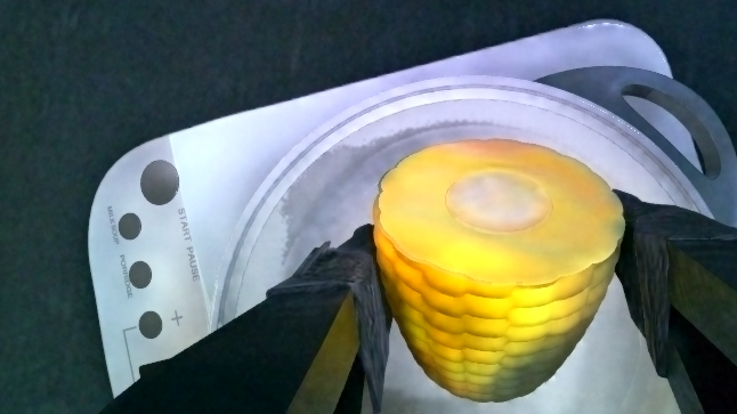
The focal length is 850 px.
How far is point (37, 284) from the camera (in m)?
0.276
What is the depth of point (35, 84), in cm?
28.4
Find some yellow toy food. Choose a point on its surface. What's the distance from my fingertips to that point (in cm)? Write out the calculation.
Where the fingertips would meet: pixel (494, 220), depth ≈ 14.6 cm
Yellow toy food: pixel (494, 242), depth ≈ 12.3 cm
Forward = object depth - fingertip depth = 12.3 - 14.6 = -2.3 cm
Right of the fingertips ≈ -0.1 cm
Down from the fingertips ≈ 0.1 cm
Total distance = √(forward² + right² + down²) = √((-2.3)² + (-0.1)² + 0.1²) = 2.3 cm
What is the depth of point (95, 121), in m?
0.282
